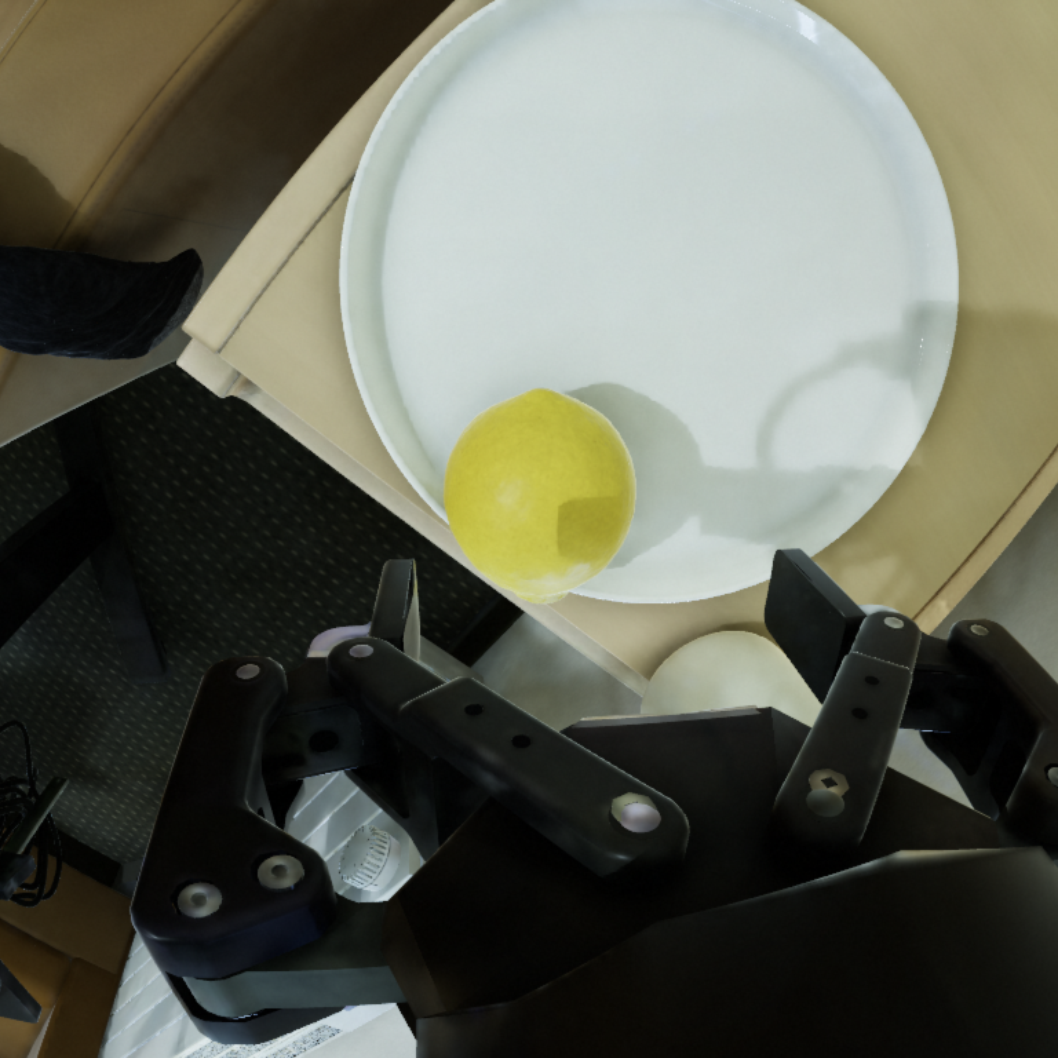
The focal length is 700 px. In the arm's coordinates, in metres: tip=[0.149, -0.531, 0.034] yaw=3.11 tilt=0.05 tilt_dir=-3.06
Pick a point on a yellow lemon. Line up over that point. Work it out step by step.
Yellow lemon: at (529, 462)
Spot straight below the gripper: (561, 506)
Gap right in the image ≈ -0.009 m
Gap up in the image ≈ 0.013 m
Image right, in the arm's axes = (cos(yaw), sin(yaw)) = (cos(3.11), sin(3.11)) = (-1.000, 0.032)
Image up, in the arm's axes = (-sin(yaw), cos(yaw)) = (-0.032, -1.000)
Move = gap right × image right + gap up × image up = -0.009 × (-1.000, 0.032) + 0.013 × (-0.032, -1.000) = (0.009, -0.013) m
New position = tip + move = (0.149, -0.531) + (0.009, -0.013) = (0.158, -0.544) m
Distance to move = √(0.009² + (-0.013)²) = 0.016 m
Lined up before the move (within 0.02 m)? 0.016 < 0.02, so yes
